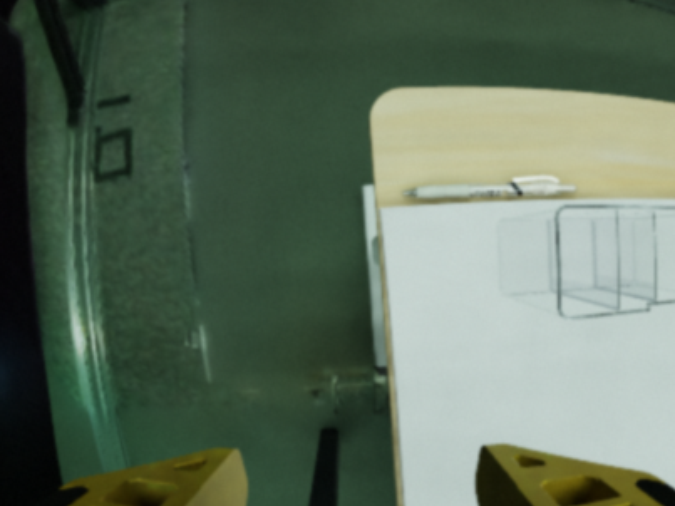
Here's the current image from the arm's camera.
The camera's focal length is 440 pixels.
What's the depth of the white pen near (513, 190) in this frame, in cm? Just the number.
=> 31.7
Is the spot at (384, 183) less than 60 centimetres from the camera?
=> Yes
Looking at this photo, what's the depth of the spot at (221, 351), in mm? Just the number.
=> 975
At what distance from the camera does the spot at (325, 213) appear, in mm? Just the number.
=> 964
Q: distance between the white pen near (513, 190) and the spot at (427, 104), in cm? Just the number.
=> 9.4
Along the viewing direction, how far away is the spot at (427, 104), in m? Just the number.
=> 0.328
